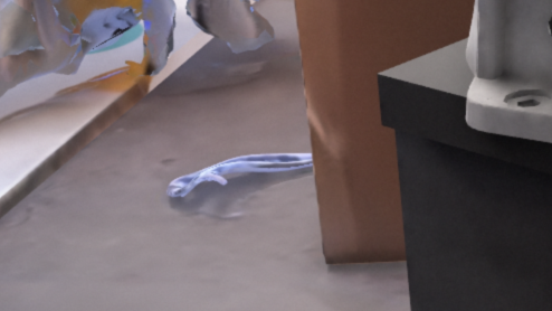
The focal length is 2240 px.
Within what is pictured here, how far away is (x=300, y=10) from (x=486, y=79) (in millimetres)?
364

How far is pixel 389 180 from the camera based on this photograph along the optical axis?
1.189m

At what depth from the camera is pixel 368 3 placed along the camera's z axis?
3.774 ft

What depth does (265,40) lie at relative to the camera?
1538mm

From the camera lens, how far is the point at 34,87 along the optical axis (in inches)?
59.68

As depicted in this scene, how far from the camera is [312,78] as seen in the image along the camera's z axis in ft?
3.843

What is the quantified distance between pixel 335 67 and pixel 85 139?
0.309 m

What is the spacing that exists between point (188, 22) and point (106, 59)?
0.086m

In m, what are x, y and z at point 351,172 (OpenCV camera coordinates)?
(0.040, 0.009, 1.190)

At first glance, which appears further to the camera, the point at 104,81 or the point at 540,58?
the point at 104,81

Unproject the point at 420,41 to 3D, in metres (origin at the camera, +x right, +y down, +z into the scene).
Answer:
(0.074, -0.058, 1.156)

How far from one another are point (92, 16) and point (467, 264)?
0.667 metres

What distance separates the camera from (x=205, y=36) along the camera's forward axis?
160.3 cm

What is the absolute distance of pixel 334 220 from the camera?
1.203 m

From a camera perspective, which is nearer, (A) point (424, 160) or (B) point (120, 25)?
(A) point (424, 160)

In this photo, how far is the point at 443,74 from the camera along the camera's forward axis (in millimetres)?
825

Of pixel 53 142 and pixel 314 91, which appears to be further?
pixel 53 142

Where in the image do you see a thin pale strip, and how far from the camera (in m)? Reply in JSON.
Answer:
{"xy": [212, 171], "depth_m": 1.312}
